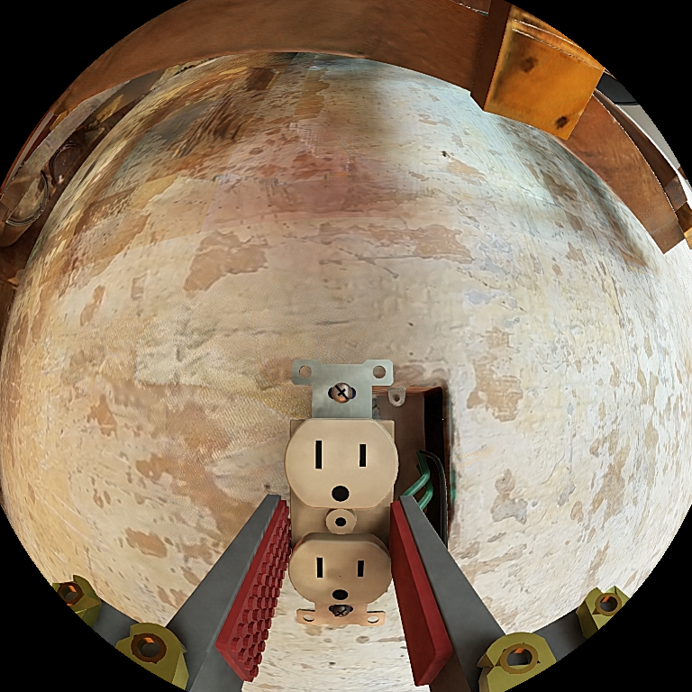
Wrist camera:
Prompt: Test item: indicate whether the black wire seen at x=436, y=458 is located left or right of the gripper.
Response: right

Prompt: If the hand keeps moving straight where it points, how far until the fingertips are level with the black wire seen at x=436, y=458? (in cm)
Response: 6.2 centimeters

